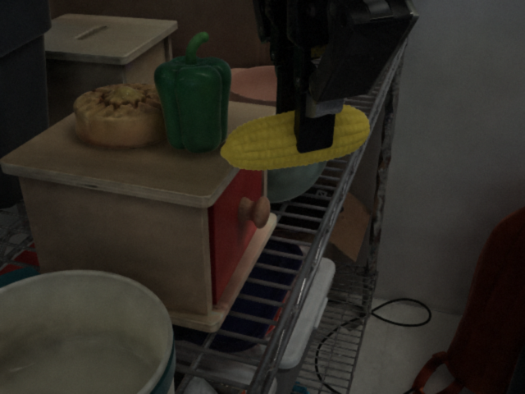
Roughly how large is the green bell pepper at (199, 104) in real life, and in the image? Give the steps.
Physical size ≈ 6.8 cm
Opposite edges: (186, 48), (210, 151)
Apparent size = √((210 - 186)² + (151 - 48)²) = 106 px
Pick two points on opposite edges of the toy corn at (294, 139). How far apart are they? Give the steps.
Physical size ≈ 3.1 cm
Opposite edges: (291, 110), (298, 165)
Apparent size = √((298 - 291)² + (165 - 110)²) = 55 px
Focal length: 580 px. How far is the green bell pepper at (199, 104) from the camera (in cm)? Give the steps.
Depth = focal length · physical size / apparent size = 580 · 6.8 / 106 = 37.2 cm
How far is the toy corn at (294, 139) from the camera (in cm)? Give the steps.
Depth = focal length · physical size / apparent size = 580 · 3.1 / 55 = 32.7 cm
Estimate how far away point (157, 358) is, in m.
0.36
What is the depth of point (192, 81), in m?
0.35
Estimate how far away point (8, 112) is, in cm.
48.3
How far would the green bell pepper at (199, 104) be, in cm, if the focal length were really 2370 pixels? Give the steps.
Depth = focal length · physical size / apparent size = 2370 · 6.8 / 106 = 152.0 cm
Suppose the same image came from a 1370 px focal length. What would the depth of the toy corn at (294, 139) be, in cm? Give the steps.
Depth = focal length · physical size / apparent size = 1370 · 3.1 / 55 = 77.2 cm
